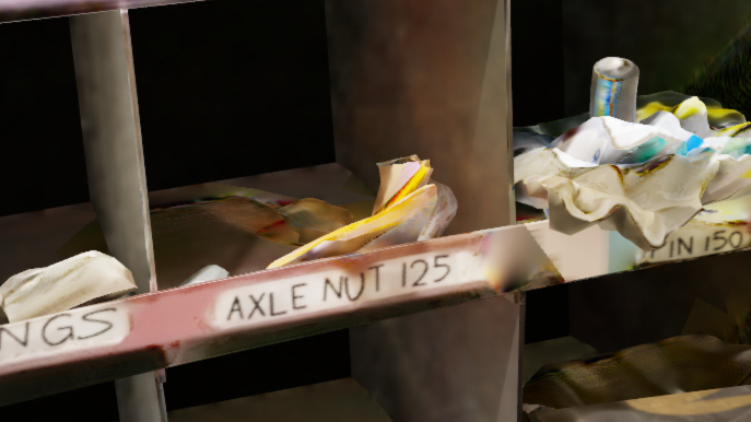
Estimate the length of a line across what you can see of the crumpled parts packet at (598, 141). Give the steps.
Actual size ≈ 9.5 cm
Edges: (545, 147), (691, 132)
Apparent size = √((691 − 545)² + (147 − 132)²) = 147 px
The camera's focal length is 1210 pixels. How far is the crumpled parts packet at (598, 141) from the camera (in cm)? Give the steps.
Distance = focal length × actual size ÷ apparent size = 1210 × 9.5 ÷ 147 = 78.2 cm
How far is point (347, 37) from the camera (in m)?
1.05
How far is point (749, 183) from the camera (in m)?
0.77
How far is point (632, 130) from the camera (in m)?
0.72
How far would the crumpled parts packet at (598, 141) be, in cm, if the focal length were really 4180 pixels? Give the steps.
Distance = focal length × actual size ÷ apparent size = 4180 × 9.5 ÷ 147 = 270.1 cm
